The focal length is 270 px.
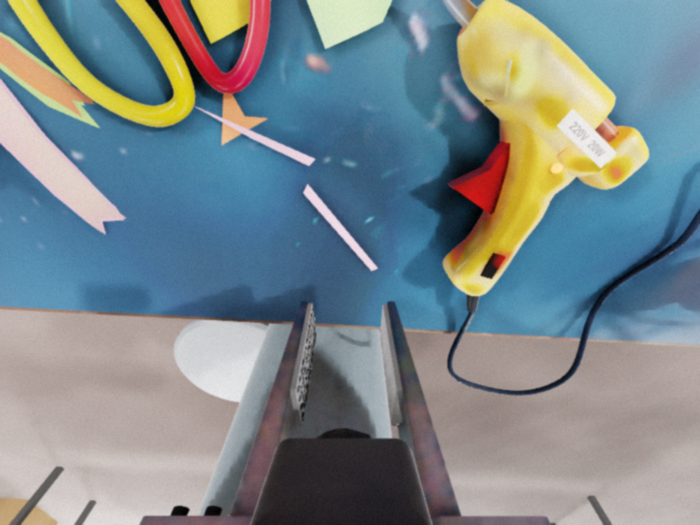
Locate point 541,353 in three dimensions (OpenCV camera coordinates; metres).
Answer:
(0.932, 0.441, 1.291)

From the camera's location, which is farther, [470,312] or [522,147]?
[470,312]

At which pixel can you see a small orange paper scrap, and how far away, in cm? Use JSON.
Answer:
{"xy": [230, 114], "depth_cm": 13.0}

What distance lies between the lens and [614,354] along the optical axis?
1.292m

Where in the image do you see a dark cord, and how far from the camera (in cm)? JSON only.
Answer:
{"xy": [553, 385], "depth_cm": 21.2}

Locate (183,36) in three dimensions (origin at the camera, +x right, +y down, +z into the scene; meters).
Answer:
(-0.068, -0.092, 0.109)

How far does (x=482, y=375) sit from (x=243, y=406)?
1.442 metres

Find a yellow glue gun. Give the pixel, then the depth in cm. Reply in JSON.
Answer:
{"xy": [539, 102], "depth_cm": 10.7}

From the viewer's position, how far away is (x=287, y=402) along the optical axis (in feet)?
0.303

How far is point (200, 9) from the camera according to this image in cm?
11.0

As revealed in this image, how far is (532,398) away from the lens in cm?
148.3

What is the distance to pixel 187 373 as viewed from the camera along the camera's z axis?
2.306 ft

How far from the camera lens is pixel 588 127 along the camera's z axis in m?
0.112

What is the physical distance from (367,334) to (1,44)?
34.9cm

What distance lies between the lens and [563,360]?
1318 mm

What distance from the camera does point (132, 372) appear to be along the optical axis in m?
1.384

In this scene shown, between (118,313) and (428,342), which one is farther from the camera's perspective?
(428,342)

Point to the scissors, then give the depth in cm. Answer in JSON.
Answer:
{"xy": [73, 72], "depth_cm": 11.6}

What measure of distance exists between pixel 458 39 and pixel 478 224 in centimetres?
8.6

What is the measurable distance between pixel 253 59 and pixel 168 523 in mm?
154

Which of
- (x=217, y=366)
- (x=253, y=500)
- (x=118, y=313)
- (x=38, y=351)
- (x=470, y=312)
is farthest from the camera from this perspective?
(x=38, y=351)
